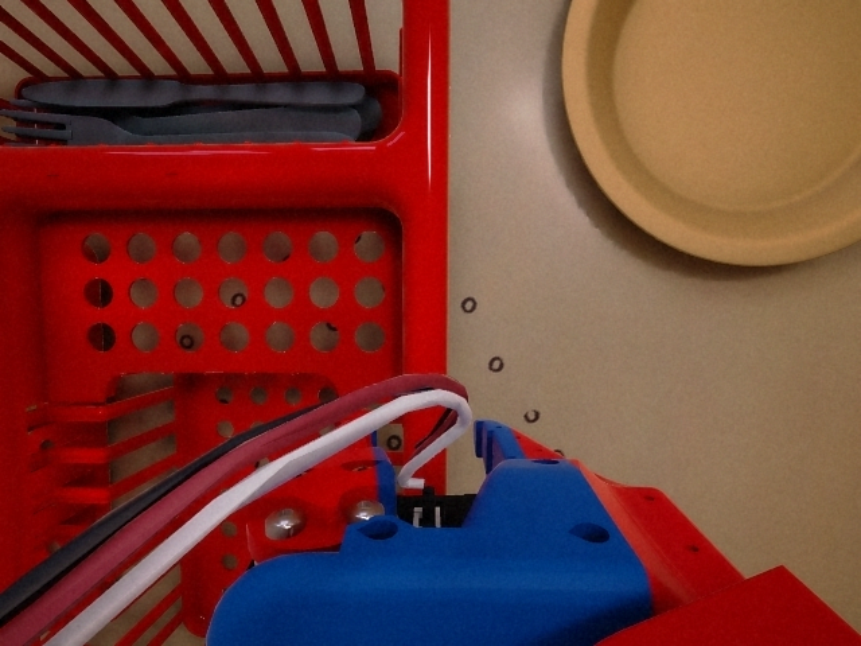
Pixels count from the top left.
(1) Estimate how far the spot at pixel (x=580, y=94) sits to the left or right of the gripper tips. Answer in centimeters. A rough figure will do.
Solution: 6 cm to the right, approximately.
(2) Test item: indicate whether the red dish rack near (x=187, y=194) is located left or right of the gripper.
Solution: Left, as far as I can tell.
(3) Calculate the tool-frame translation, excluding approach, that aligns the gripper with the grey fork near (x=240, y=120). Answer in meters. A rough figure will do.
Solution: It's 0.08 m to the left and 0.11 m up.
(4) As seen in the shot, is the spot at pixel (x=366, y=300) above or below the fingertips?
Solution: The spot at pixel (x=366, y=300) appears above the fingertips in the shot.
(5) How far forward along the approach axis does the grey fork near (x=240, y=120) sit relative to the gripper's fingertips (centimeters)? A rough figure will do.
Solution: 6 cm or so.
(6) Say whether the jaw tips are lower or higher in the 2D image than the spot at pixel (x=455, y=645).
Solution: In the 2D image, the jaw tips appear higher than the spot at pixel (x=455, y=645).
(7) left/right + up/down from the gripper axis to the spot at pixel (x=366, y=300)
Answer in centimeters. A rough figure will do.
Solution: To center the spot at pixel (x=366, y=300) on the tool axis, the gripper moves 3 cm to the left and 3 cm up.
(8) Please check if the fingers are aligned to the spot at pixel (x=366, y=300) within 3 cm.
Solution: no
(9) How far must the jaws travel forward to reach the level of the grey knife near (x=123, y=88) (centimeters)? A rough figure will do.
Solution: 6 cm along the approach axis.
